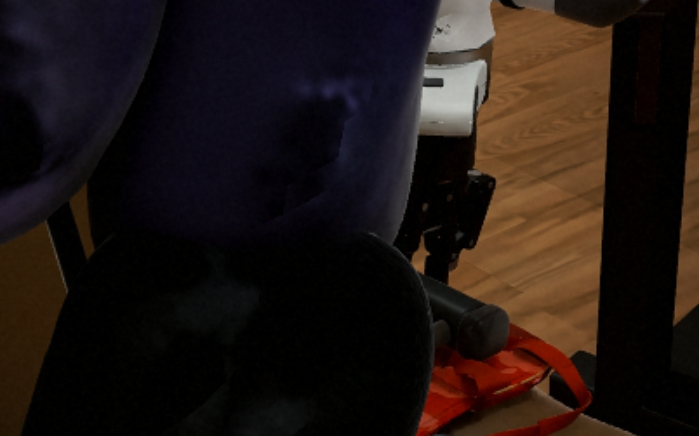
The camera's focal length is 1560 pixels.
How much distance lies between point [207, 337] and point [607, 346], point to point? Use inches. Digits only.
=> 54
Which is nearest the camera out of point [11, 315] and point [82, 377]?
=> point [82, 377]
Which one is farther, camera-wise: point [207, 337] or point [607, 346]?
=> point [607, 346]
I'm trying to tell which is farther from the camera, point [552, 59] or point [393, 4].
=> point [552, 59]
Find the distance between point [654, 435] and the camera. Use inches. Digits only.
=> 69
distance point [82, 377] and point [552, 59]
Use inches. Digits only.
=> 104
